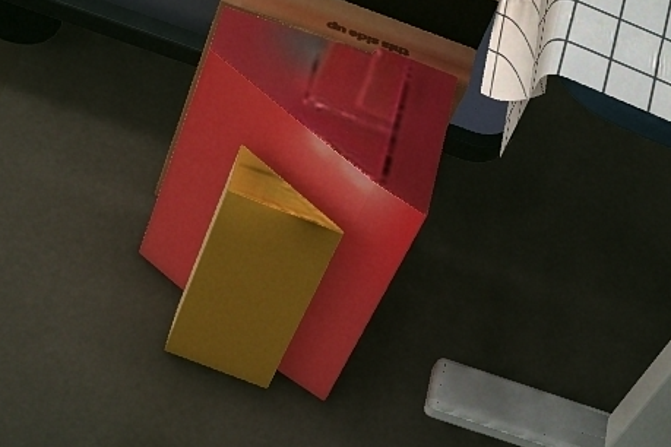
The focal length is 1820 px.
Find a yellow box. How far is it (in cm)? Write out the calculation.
Position in the image: (239, 270)
Edges: (201, 247), (315, 291)
Apparent span = sqrt((315 - 201)**2 + (291 - 247)**2) = 122 px
True span ~ 12.5 cm
Depth = focal length * true span / apparent span = 1820 * 12.5 / 122 = 186.5 cm
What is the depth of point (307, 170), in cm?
182.2
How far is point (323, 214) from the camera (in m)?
1.846
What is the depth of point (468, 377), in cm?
209.0
